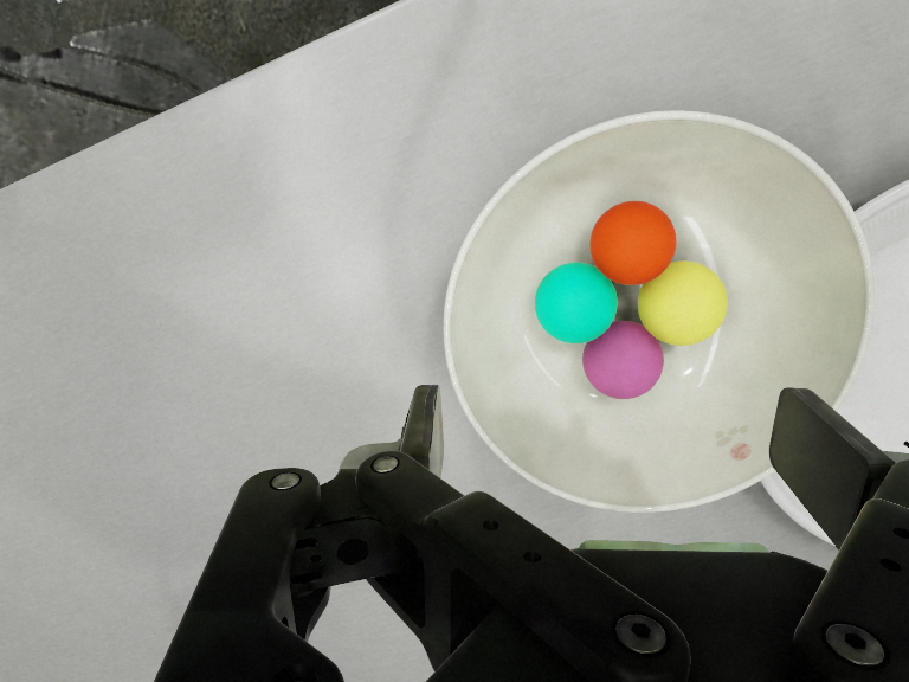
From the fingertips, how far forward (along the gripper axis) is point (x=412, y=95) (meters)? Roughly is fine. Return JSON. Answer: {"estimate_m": 0.17}
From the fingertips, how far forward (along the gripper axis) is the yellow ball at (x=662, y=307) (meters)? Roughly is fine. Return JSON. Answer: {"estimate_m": 0.12}
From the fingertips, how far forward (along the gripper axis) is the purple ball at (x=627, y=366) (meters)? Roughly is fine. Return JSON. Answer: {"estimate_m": 0.11}
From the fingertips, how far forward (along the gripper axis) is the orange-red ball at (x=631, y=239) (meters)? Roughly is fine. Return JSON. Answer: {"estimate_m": 0.11}
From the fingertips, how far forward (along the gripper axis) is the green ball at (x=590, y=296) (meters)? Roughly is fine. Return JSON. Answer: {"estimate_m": 0.12}
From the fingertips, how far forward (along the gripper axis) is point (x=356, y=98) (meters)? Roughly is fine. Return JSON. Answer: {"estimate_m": 0.17}
